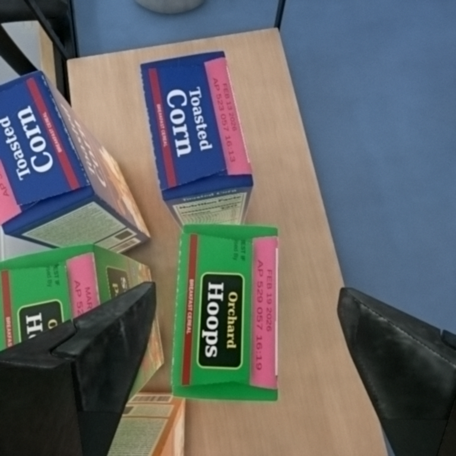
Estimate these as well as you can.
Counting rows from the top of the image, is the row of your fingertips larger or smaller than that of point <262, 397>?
smaller
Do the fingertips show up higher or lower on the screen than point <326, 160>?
lower
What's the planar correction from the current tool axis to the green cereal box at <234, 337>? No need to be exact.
0 cm to the left, 3 cm down
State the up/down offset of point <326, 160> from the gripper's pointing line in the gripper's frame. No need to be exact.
2 cm up
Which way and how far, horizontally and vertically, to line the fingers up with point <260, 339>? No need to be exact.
1 cm to the right, 3 cm down
